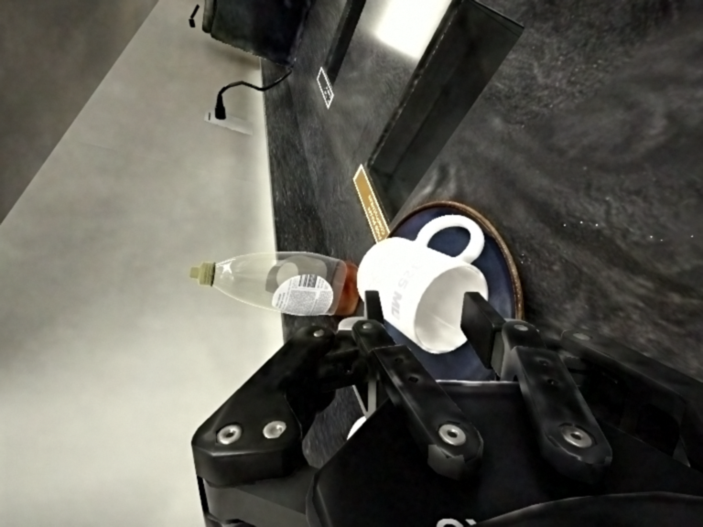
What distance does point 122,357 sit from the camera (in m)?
0.363

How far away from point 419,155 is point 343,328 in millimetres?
478

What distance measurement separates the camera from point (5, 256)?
38.0cm

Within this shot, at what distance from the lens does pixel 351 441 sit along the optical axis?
72 millimetres

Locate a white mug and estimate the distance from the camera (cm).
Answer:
[439, 280], 32.4 cm

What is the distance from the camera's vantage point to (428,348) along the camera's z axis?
258 mm

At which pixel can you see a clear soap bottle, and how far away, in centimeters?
[317,289], 44.8 centimeters

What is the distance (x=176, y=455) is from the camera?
32.6 cm

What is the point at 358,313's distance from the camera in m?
0.485

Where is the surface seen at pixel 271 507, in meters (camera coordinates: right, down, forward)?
(-0.016, 0.050, 0.065)

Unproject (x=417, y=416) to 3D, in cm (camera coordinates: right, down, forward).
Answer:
(1.4, 3.3, 6.9)

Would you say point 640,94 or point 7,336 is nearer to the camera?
point 640,94

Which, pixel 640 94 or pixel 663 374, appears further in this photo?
pixel 640 94

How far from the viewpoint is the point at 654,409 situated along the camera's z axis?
0.309ft

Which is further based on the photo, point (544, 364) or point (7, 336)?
point (7, 336)

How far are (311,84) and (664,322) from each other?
924 mm

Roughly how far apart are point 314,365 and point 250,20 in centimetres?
121.6

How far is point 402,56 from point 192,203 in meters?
0.423

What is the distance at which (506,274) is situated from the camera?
253mm
